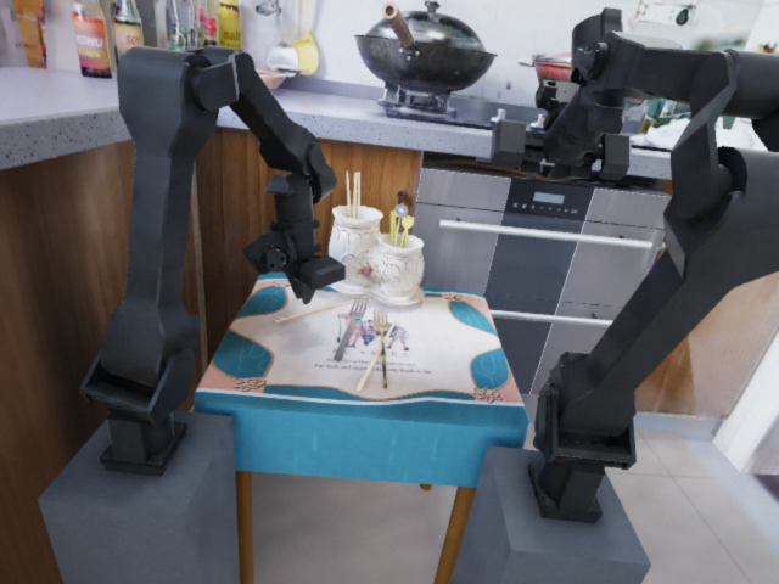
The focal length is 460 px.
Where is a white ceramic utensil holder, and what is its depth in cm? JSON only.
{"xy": [363, 243], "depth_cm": 83.9}
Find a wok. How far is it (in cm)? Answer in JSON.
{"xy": [410, 49], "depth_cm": 105.9}
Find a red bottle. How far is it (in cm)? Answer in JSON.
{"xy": [93, 21], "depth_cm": 100.7}
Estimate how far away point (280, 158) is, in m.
0.637
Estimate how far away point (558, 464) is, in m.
0.474
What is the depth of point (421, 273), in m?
0.859
